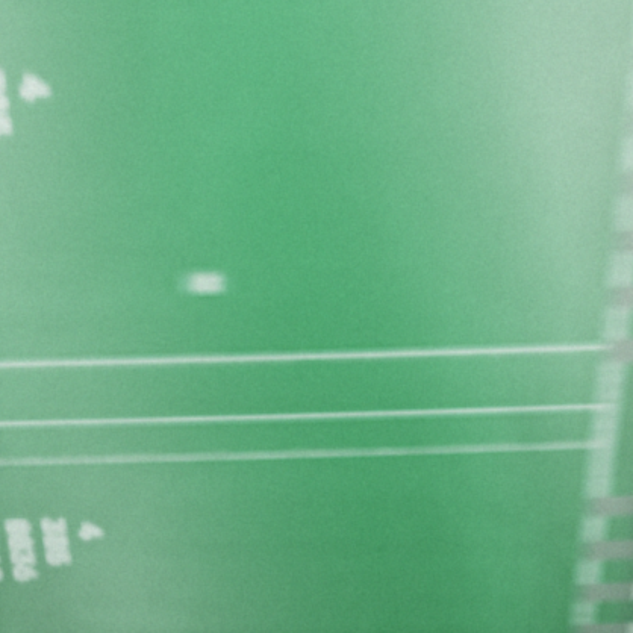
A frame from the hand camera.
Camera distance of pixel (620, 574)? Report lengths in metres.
0.102 m
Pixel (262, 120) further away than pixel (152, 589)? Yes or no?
No
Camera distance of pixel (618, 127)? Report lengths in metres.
0.082 m
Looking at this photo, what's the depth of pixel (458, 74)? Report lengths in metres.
0.079 m
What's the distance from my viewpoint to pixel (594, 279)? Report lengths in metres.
0.087 m
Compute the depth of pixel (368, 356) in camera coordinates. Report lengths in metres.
0.090 m
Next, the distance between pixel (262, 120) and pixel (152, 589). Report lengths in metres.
0.044 m
